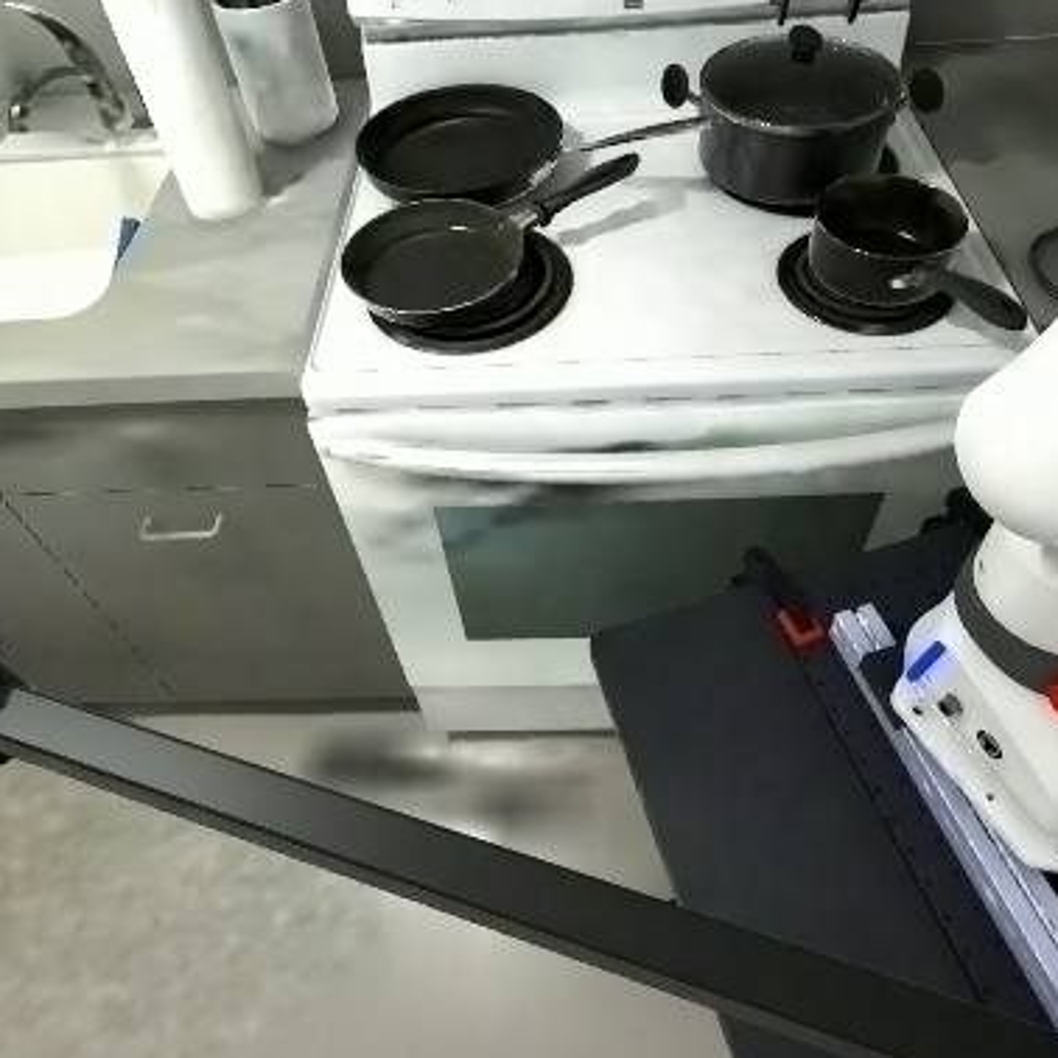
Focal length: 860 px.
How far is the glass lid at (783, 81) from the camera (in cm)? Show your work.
Real size: about 22.9 cm
Edges: (700, 81), (903, 81)
Size in pixels = 903 - 700 = 203 px
Depth = focal length * real size / size in pixels = 860 * 22.9 / 203 = 97.0 cm
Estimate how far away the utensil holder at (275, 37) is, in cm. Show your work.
Real size: about 11.8 cm
Edges: (235, 71), (318, 43)
Size in pixels = sqrt((318 - 235)^2 + (71 - 43)^2) = 88 px
Depth = focal length * real size / size in pixels = 860 * 11.8 / 88 = 115.3 cm
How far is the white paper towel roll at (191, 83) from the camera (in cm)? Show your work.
Real size: about 9.3 cm
Edges: (145, 100), (223, 73)
Size in pixels = sqrt((223 - 145)^2 + (100 - 73)^2) = 83 px
Depth = focal length * real size / size in pixels = 860 * 9.3 / 83 = 96.4 cm
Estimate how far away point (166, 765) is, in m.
0.278
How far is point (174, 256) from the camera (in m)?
1.056
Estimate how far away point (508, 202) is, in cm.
109.4
